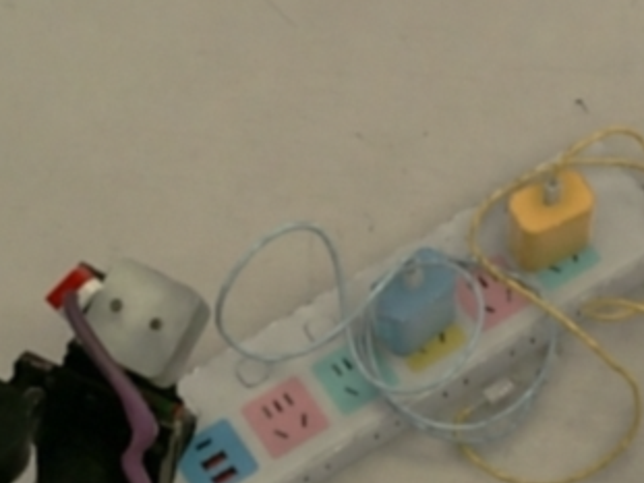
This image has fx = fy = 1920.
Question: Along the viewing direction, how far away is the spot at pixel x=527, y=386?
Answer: Roughly 100.0cm from the viewpoint.

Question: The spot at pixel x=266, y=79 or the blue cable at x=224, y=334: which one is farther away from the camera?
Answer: The spot at pixel x=266, y=79, by depth.

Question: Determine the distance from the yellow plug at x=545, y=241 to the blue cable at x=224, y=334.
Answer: Around 19.4cm.

